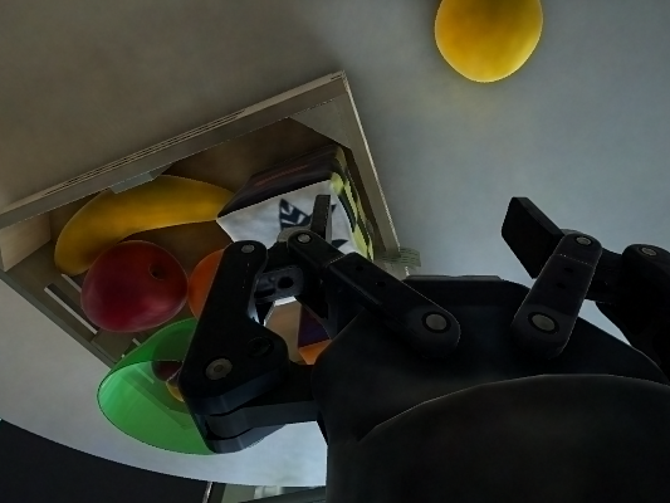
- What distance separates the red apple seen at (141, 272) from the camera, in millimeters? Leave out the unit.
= 261
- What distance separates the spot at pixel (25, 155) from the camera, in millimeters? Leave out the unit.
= 269
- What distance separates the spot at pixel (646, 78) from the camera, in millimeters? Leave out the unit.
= 222
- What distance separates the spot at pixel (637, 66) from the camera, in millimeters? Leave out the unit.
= 218
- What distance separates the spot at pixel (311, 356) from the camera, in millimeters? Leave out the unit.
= 268
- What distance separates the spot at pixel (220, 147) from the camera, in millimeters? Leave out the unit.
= 255
